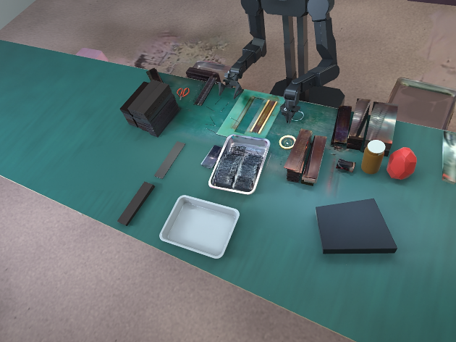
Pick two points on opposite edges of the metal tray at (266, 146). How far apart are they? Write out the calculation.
Real span ≈ 26.4 cm
Edge pixels: (218, 156), (261, 170)
Span in pixels = sqrt((261 - 218)^2 + (170 - 156)^2) = 45 px
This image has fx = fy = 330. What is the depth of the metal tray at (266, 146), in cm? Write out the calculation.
Distance from the camera = focal length * real span / span in pixels = 330 * 26.4 / 45 = 193.6 cm
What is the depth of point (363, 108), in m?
1.794
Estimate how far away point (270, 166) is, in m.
1.836
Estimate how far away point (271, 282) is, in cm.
149.6
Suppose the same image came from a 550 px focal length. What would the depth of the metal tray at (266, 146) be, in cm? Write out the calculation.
Distance from the camera = focal length * real span / span in pixels = 550 * 26.4 / 45 = 322.7 cm
